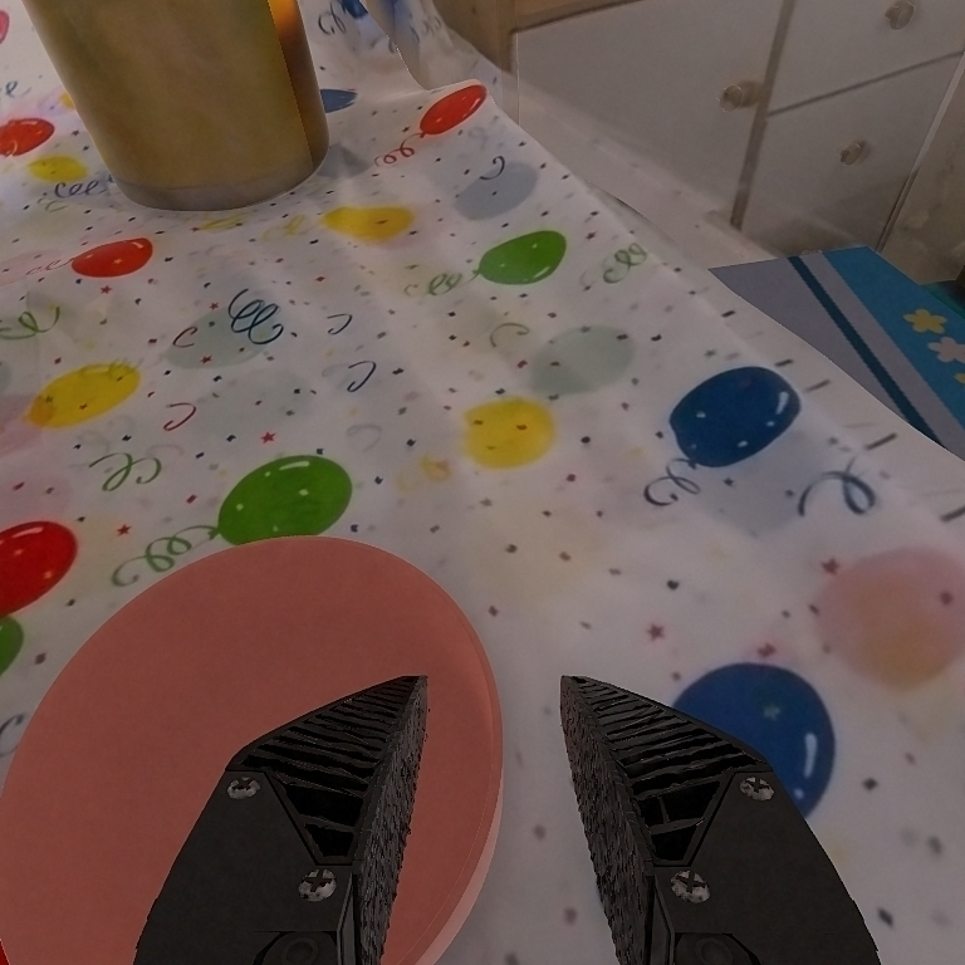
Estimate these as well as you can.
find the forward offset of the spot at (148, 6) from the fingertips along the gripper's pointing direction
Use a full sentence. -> Measured along the approach axis, the fingertips are short of the spot at (148, 6) by 19.9 centimetres.
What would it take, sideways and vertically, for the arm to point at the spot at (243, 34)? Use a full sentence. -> Depth aside, aligning with the spot at (243, 34) needs a move of 12.3 centimetres to the left and 23.4 centimetres up.
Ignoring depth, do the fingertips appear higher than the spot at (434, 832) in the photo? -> Yes.
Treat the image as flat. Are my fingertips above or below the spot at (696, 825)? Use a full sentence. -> In the image, the fingertips are above the spot at (696, 825).
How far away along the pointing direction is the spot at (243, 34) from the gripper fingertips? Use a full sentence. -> Ignoring sideways offset, the spot at (243, 34) is ahead of the fingertips along the approach axis by 22.5 centimetres.
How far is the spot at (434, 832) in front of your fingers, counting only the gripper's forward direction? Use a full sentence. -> Moving straight along its axis, the tool tip reaches the level of the spot at (434, 832) after 1.0 centimetres.
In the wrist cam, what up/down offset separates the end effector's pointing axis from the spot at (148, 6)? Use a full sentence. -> Viewed through the wrist-mounted camera, the spot at (148, 6) is displaced vertically from the gripper's boresight by 23.5 centimetres up.
